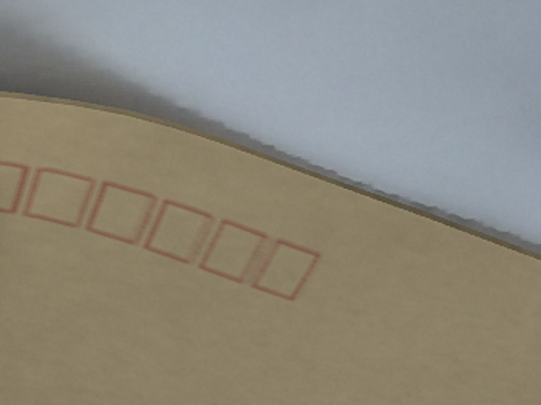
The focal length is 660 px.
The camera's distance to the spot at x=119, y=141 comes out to 3.9in.
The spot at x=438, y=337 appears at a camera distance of 4.8in.
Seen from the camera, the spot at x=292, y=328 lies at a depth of 4.7in.
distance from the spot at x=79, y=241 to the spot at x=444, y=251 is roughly 2.4in
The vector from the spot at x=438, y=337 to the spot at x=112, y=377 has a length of 2.5in.
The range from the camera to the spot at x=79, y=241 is 4.3in.
